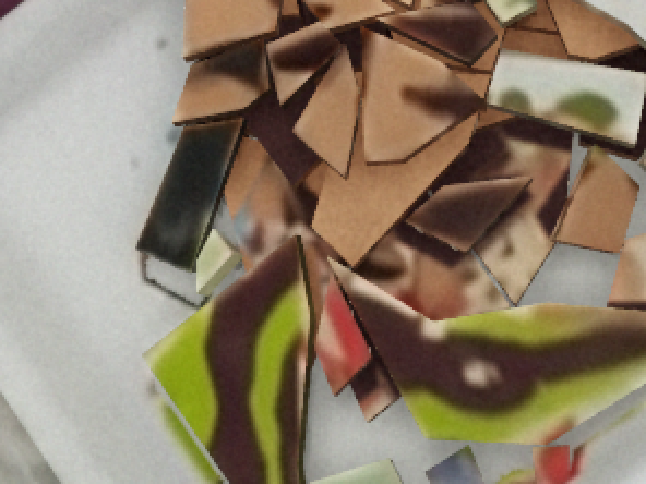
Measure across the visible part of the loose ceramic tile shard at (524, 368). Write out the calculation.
Actual size ≈ 3.3 cm
Edges: (513, 442), (534, 305)
Size in pixels = √((534 - 513)² + (442 - 305)²) = 139 px
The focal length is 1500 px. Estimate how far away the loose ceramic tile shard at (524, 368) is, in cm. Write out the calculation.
Distance from the camera = focal length · actual size / size in pixels = 1500 · 3.3 / 139 = 35.6 cm
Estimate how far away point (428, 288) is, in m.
0.371
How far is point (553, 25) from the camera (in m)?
0.383
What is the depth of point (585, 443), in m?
0.355
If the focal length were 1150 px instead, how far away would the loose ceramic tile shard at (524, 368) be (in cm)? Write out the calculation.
Distance from the camera = focal length · actual size / size in pixels = 1150 · 3.3 / 139 = 27.3 cm
